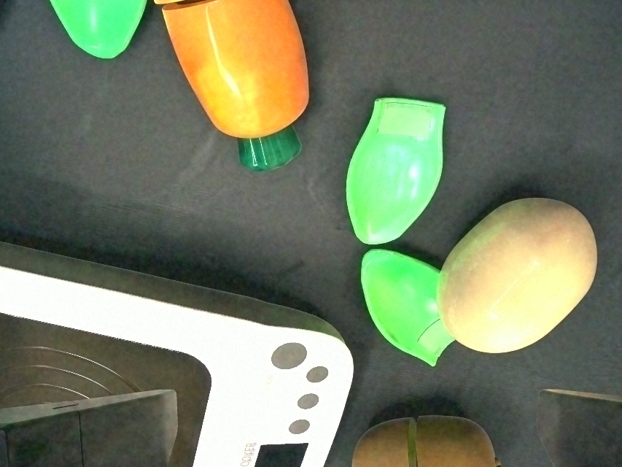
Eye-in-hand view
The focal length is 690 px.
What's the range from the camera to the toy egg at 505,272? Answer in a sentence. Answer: Looking through the camera, the toy egg at 505,272 is about 221 mm away.
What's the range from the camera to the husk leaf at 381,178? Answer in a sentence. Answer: Looking through the camera, the husk leaf at 381,178 is about 245 mm away.
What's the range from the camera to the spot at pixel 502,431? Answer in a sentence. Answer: Looking through the camera, the spot at pixel 502,431 is about 311 mm away.
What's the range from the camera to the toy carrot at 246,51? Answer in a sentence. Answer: Looking through the camera, the toy carrot at 246,51 is about 191 mm away.
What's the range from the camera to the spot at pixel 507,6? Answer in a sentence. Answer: Looking through the camera, the spot at pixel 507,6 is about 215 mm away.
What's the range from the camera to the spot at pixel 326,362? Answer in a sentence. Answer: Looking through the camera, the spot at pixel 326,362 is about 261 mm away.
